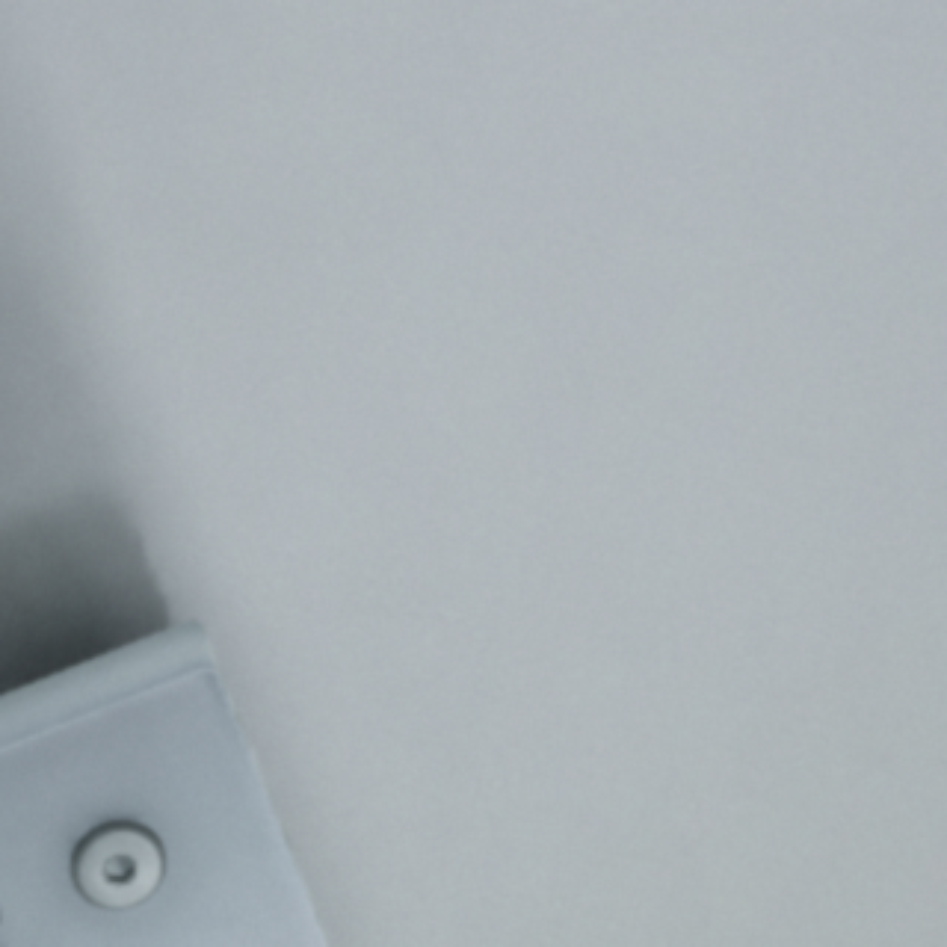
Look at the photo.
What gripper opening do I need for the silver screw? Roughly is fine.
1 cm
Camera-to-silver screw range?
A: 18 cm
B: 5 cm
C: 10 cm
A
